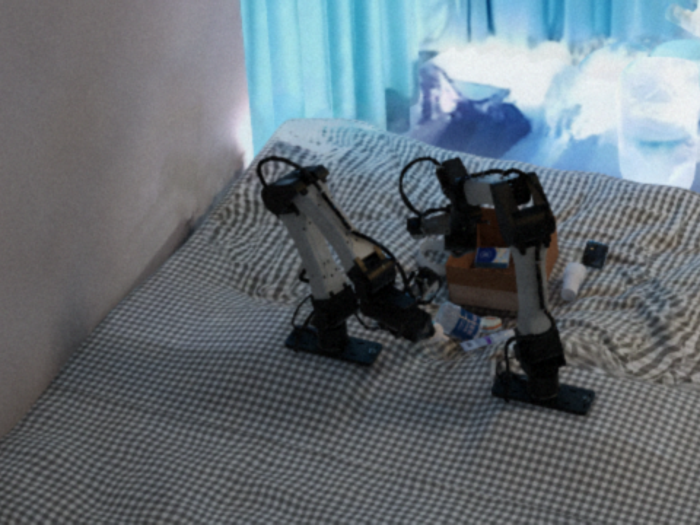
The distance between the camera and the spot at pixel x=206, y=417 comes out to 12 ft.
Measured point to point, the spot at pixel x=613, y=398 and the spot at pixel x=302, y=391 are 2 ft apart.
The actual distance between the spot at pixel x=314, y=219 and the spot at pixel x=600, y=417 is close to 2 ft.
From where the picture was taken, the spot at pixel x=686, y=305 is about 12 ft away.
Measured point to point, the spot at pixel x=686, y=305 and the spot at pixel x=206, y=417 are 3 ft apart.
